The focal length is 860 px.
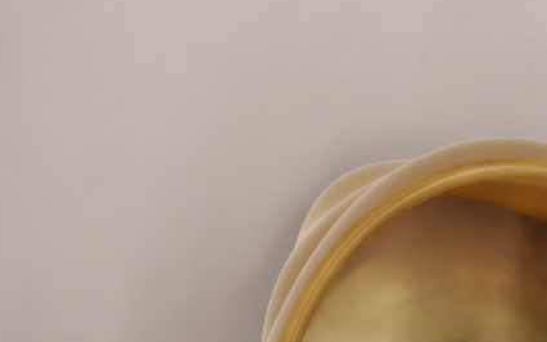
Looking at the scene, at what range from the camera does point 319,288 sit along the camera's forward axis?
0.289ft

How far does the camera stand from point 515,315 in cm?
16.0

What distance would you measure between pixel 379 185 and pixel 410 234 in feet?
0.219

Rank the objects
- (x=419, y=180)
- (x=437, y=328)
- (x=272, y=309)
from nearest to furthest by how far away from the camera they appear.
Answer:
(x=419, y=180)
(x=272, y=309)
(x=437, y=328)

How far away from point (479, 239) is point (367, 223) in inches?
3.04

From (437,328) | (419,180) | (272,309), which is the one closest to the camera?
(419,180)

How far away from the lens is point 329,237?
9.4 centimetres

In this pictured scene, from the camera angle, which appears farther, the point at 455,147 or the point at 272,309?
the point at 272,309

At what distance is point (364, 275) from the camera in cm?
16.0

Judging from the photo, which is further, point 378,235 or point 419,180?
point 378,235

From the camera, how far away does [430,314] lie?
0.160m

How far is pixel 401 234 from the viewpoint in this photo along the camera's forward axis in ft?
0.526

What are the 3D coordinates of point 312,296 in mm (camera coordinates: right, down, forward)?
(4, 13, 88)

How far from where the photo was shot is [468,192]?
156 mm

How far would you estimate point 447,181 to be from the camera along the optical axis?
0.294 ft

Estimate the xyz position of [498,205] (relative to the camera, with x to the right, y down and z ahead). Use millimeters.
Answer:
(42, 6, 160)

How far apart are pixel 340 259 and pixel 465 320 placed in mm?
79

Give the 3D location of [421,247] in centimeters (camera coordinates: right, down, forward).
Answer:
(2.8, 1.4, 16.0)

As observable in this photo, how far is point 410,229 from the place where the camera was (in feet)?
0.526

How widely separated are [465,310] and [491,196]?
0.072 ft
